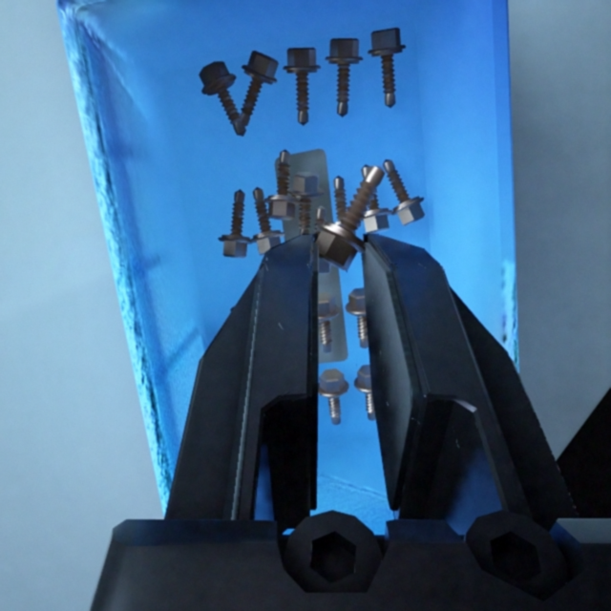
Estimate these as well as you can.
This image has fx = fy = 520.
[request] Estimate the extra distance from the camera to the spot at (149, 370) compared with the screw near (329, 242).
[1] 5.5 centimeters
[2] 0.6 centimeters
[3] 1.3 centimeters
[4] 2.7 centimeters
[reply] [4]
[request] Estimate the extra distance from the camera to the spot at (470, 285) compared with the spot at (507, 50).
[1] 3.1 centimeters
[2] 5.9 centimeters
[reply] [1]
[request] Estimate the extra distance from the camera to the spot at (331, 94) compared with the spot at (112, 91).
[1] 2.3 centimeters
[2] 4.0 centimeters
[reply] [2]
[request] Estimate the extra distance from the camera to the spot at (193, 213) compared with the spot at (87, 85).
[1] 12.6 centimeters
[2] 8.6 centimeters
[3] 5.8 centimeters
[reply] [3]
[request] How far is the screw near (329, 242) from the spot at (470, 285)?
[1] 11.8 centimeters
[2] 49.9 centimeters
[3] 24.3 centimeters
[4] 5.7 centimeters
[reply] [4]
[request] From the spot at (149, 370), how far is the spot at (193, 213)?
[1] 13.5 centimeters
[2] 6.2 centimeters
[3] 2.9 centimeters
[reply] [2]
